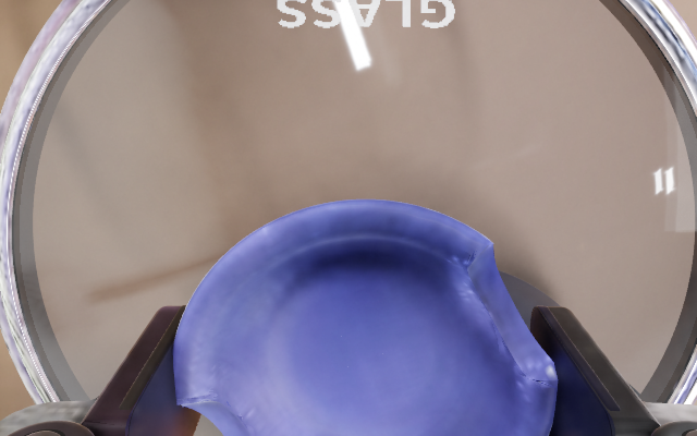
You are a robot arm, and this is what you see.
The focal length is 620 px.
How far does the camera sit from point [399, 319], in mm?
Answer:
About 109 mm from the camera.
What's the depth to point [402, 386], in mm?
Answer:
I'd say 112 mm.
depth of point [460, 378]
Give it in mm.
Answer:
It's about 110 mm away.
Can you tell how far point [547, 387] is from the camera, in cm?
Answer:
Approximately 9.8 cm.
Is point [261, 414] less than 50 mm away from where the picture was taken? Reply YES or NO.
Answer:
NO
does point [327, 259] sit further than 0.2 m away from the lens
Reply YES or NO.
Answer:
NO
